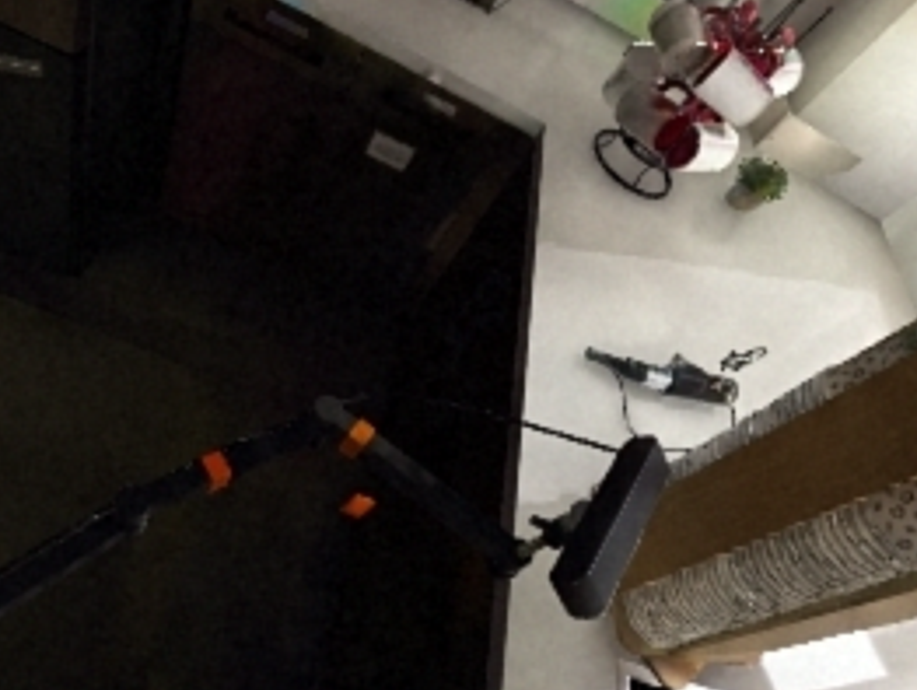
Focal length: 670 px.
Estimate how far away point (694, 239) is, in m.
1.399
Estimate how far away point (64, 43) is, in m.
1.192
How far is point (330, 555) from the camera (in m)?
1.679
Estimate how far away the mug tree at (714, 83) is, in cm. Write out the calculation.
Physical size ~ 25.8 cm
Edge pixels: (647, 27), (755, 117)
Size in pixels = sqrt((755 - 647)**2 + (117 - 27)**2) = 141 px
Distance = focal length * physical size / size in pixels = 670 * 25.8 / 141 = 122.6 cm
